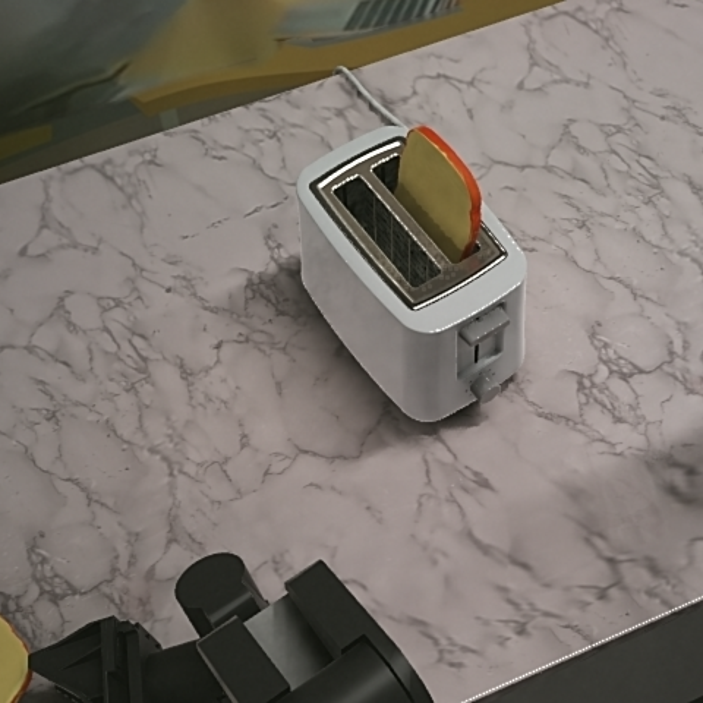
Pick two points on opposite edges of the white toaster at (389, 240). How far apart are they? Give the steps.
Actual span ≈ 26.9 cm
Opposite edges: (326, 155), (500, 387)
Span in pixels = √((500 - 326)² + (387 - 155)²) = 290 px
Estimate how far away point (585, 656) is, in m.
1.16
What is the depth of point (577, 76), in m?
1.49
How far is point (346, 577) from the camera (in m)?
1.18
